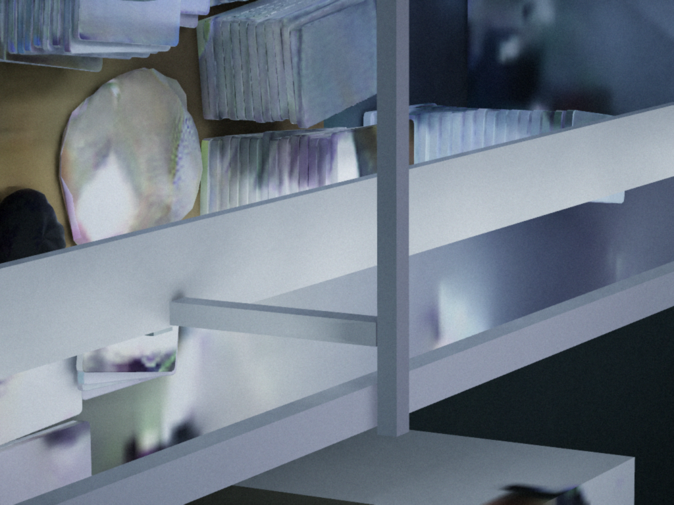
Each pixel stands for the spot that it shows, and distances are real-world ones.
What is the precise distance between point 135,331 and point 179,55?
1044mm

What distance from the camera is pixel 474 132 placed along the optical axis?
4.711m

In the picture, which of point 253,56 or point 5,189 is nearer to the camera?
point 5,189

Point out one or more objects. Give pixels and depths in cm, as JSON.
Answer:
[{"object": "thin rectangular slab", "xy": [212, 75], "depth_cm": 419.1}, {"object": "translucent bag", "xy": [115, 152], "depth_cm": 396.8}]

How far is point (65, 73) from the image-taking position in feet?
12.777

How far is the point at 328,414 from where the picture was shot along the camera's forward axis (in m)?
3.024

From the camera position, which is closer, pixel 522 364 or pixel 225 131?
pixel 522 364

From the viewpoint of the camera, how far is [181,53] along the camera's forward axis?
4156 mm

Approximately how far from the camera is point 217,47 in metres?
4.179

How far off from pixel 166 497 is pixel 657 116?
193.5cm

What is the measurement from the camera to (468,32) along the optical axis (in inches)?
197.27

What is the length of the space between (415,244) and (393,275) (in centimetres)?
69.3

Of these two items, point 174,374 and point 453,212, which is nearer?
point 453,212

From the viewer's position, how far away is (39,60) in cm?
374.0

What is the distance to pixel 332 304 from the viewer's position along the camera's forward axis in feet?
15.251

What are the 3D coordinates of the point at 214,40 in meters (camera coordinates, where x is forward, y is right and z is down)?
(4.179, -0.188, -0.325)

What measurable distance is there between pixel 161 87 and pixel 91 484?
4.877 ft

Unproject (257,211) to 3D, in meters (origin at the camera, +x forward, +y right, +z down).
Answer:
(3.401, -0.099, -0.051)
